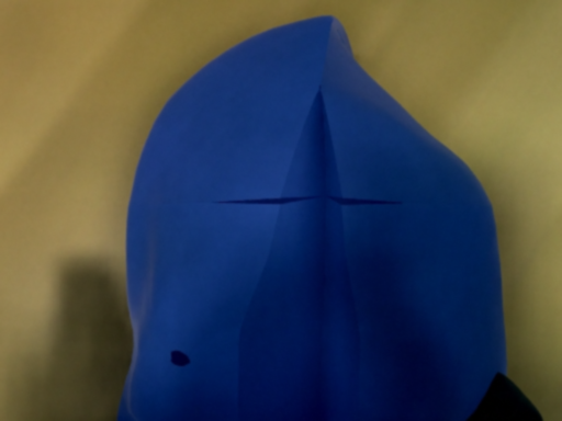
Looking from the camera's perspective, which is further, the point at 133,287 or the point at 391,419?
the point at 133,287

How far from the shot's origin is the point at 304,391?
0.086 metres

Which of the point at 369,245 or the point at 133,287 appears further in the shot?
the point at 133,287

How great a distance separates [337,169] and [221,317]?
0.077 ft

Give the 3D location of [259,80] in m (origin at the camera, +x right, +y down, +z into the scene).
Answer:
(-0.003, -0.019, 0.091)

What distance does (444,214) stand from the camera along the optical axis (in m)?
0.081

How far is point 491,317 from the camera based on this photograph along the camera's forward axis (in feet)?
0.280

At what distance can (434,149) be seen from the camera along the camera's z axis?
0.086 metres

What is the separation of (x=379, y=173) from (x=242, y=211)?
1.8cm

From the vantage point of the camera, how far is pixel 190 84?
105 mm

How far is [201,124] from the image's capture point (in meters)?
0.094

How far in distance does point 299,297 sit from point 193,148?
2.7 centimetres

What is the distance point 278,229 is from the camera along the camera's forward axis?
7.9 centimetres

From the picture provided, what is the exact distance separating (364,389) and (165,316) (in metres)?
0.027

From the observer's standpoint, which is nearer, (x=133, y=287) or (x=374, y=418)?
(x=374, y=418)

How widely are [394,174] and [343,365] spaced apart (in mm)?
25

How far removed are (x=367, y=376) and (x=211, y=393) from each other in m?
0.019

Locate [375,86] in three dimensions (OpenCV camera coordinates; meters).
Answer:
(0.014, -0.019, 0.094)

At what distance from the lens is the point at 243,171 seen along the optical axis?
0.083 m

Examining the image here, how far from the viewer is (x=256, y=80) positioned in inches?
3.62

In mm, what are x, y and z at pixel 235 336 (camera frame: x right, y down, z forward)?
(-5, 15, 74)
